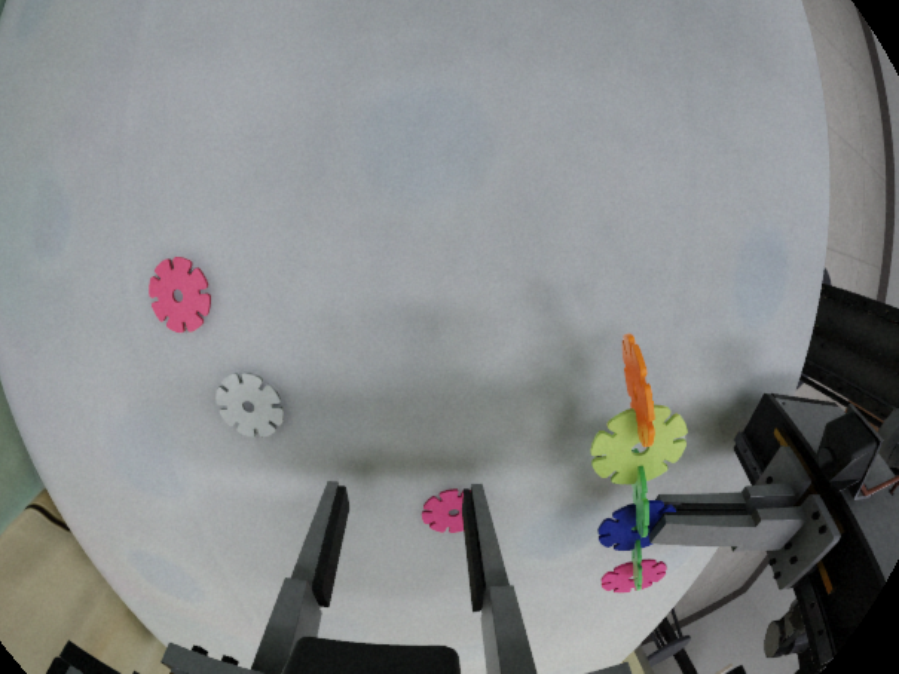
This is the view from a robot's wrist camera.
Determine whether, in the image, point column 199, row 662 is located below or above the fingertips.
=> below
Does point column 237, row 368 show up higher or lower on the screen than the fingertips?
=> higher
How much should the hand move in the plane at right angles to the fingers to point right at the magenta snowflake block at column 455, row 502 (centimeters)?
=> 2.3 to the right, 3.8 down
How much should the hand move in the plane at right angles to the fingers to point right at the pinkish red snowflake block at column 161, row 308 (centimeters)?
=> 10.6 to the left, 6.5 up
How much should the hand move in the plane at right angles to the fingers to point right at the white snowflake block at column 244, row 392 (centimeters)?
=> 7.0 to the left, 2.6 up
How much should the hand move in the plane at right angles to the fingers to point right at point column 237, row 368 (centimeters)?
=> 7.3 to the left, 3.6 up
